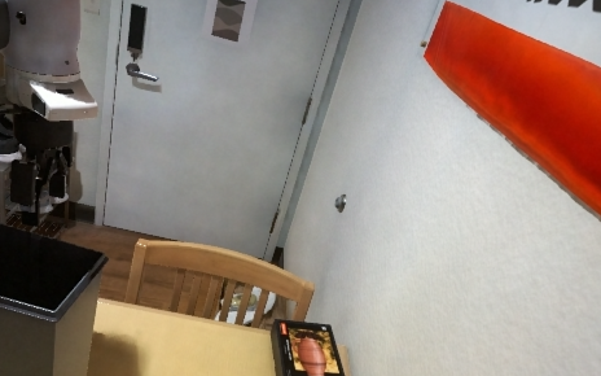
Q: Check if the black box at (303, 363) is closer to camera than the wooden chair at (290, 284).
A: yes
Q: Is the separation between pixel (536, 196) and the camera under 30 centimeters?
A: no
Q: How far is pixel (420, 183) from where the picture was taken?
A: 101.3 centimeters
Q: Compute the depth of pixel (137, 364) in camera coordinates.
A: 96.1 centimeters
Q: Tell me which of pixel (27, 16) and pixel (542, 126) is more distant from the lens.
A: pixel (542, 126)
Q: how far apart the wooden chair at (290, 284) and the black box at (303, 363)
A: 23.2 centimeters
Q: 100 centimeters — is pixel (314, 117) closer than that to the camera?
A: no
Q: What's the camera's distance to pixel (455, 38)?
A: 101.1 centimeters
